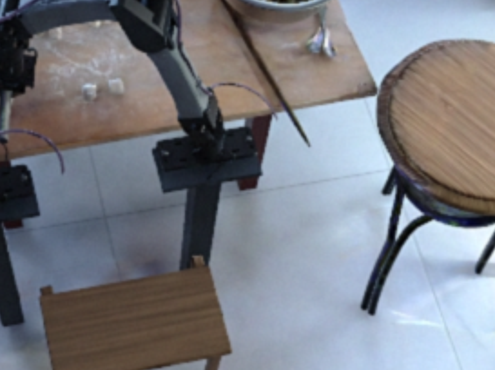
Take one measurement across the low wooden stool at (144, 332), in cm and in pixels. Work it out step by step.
True size: about 38.6 cm
Edges: (49, 356), (222, 314)
Size in the image = sqrt((222 - 49)^2 + (356 - 314)^2) = 178 px
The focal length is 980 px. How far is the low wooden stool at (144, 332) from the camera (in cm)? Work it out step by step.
Depth = focal length * true size / size in the image = 980 * 38.6 / 178 = 212.5 cm
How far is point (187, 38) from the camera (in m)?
2.18
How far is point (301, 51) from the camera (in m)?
2.19
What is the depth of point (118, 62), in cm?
213.5
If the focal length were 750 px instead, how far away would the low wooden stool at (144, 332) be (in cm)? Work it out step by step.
Depth = focal length * true size / size in the image = 750 * 38.6 / 178 = 162.6 cm
